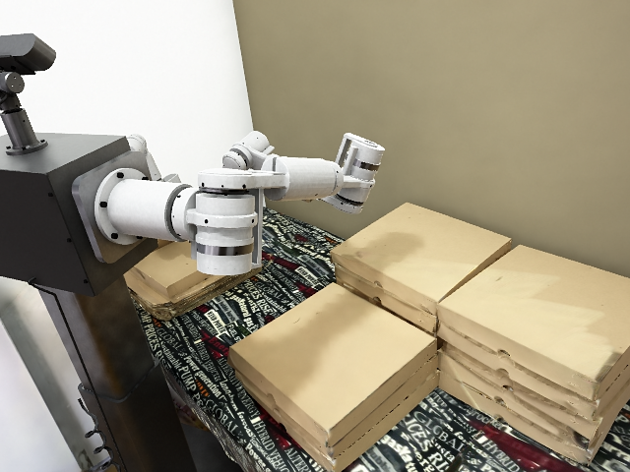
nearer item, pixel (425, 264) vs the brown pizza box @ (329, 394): the brown pizza box @ (329, 394)
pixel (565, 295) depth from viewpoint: 38 inches
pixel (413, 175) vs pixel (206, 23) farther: pixel (206, 23)
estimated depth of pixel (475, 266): 43 inches
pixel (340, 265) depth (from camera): 47 inches
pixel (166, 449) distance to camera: 46 inches
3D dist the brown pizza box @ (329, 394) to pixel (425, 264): 15 inches
